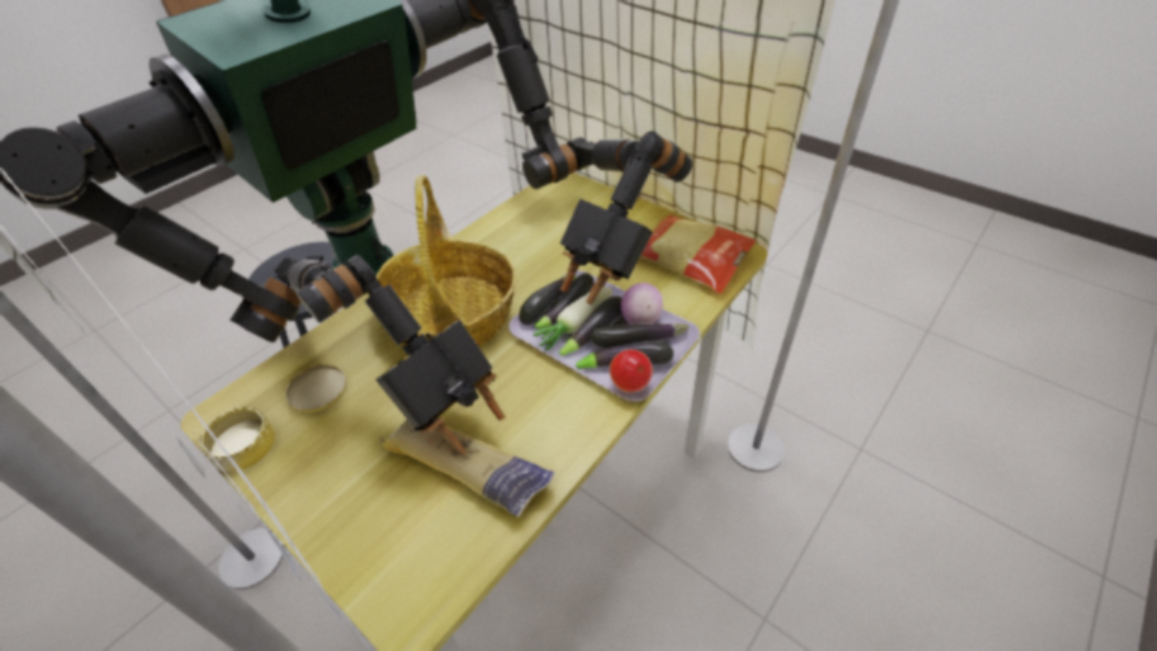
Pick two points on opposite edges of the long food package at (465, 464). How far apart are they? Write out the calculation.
Real span: about 24.0 cm
Endpoints: (391, 434), (536, 494)
Apparent span = sqrt((536 - 391)^2 + (494 - 434)^2) = 157 px
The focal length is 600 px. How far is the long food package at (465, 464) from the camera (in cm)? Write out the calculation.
Depth = focal length * real span / apparent span = 600 * 24.0 / 157 = 91.7 cm
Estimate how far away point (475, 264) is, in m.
1.189
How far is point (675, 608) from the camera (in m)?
1.469
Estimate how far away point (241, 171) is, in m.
1.028
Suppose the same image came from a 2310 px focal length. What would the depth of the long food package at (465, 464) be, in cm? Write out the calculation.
Depth = focal length * real span / apparent span = 2310 * 24.0 / 157 = 353.1 cm
